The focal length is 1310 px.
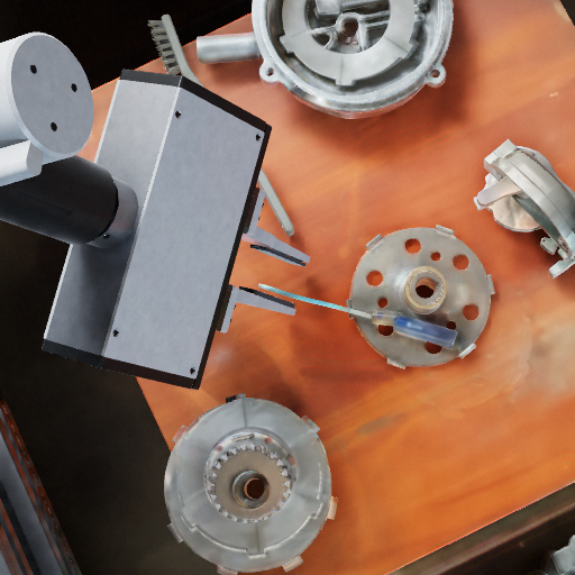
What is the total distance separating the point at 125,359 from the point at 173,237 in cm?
6.8

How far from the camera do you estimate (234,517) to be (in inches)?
30.40

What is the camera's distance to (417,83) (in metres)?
0.812

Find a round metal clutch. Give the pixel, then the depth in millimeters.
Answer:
(198, 447), 777 millimeters

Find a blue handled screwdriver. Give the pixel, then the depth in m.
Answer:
(422, 330), 0.802 m

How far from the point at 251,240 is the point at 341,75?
0.136 m

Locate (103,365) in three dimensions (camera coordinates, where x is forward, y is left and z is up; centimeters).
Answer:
(65.3, 9.2, -3.9)

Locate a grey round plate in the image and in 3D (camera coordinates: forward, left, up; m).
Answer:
(455,295), at (0.815, -0.104, -0.005)

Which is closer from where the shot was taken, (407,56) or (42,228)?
(42,228)

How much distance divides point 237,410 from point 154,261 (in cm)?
14.5

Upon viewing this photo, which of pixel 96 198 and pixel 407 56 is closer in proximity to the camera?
pixel 96 198

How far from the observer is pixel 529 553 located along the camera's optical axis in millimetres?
862

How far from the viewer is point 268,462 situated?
77.5 centimetres

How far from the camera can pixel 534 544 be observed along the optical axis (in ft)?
2.831

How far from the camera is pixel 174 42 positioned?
2.761 feet

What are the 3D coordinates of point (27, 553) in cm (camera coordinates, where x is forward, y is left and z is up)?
(71.3, 14.1, -14.4)

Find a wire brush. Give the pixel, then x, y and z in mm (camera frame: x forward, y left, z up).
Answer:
(178, 57), at (840, 70, 147)

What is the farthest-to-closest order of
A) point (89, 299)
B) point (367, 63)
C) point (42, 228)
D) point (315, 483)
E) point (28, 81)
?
point (367, 63) → point (315, 483) → point (89, 299) → point (42, 228) → point (28, 81)

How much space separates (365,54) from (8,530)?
1.239 ft

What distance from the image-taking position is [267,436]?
776 millimetres

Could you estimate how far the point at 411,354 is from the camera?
81.1 cm
